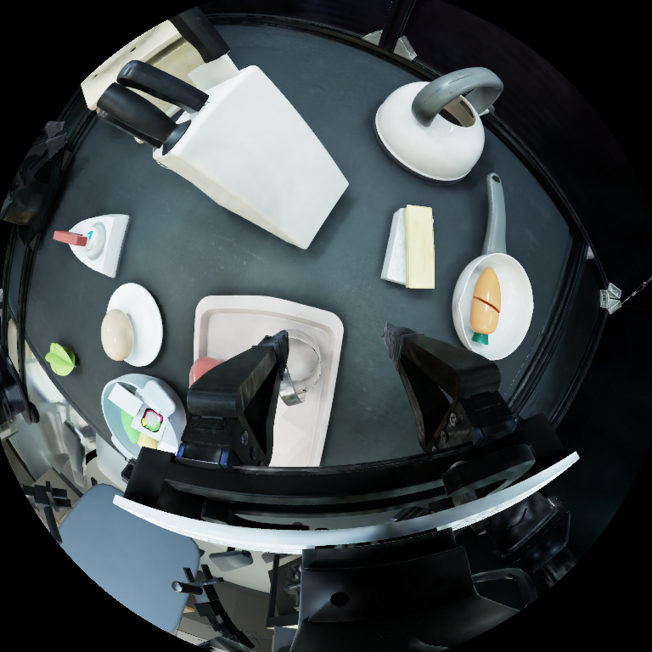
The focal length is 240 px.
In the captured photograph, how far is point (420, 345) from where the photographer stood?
102mm

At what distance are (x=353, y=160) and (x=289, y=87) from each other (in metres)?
0.136

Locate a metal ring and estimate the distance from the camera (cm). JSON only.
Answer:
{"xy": [288, 388], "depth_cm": 16.2}

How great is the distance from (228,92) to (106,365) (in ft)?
1.156

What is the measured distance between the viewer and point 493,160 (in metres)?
0.203

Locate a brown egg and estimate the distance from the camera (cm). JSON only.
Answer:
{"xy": [119, 334], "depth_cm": 19.0}

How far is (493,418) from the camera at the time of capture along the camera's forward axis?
6.2 centimetres

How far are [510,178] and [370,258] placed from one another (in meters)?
0.245

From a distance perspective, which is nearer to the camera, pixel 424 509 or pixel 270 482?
pixel 270 482

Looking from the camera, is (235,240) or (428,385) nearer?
(428,385)

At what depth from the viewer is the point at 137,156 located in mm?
183

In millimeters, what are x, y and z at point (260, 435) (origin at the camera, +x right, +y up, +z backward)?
(-30, -50, -97)

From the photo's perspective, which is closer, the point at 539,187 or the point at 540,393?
the point at 539,187

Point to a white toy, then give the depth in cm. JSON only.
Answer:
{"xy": [104, 236], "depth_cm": 17.6}

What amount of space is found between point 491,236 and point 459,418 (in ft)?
0.716

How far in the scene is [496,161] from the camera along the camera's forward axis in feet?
0.666

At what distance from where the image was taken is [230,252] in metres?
0.217

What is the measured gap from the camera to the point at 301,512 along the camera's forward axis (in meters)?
0.065

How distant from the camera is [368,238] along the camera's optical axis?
0.721 feet

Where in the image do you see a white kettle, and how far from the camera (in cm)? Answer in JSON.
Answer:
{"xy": [434, 149], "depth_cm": 15.9}

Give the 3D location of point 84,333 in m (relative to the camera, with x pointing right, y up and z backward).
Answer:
(-0.357, -0.011, -0.221)
